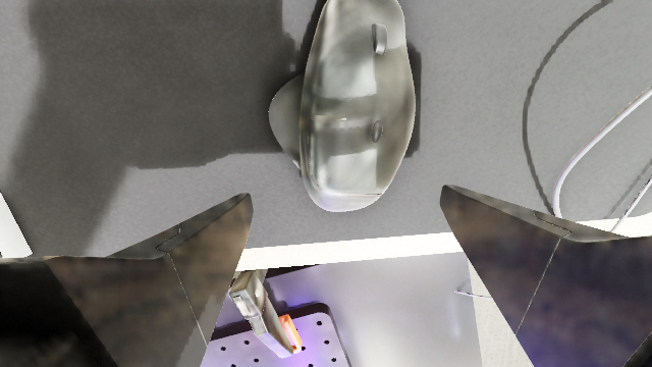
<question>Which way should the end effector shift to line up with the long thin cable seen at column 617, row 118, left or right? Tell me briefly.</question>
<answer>Right.</answer>
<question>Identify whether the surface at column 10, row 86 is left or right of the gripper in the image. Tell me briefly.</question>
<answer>My answer: left.</answer>
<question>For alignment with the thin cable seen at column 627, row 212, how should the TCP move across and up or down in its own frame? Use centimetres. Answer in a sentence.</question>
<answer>It's 20.8cm right and 3.9cm down in the gripper's frame.</answer>
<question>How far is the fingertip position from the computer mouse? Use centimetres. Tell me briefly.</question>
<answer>About 3.1cm.</answer>
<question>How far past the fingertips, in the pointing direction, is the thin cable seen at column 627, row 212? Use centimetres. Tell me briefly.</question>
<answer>4.9cm along the approach axis.</answer>
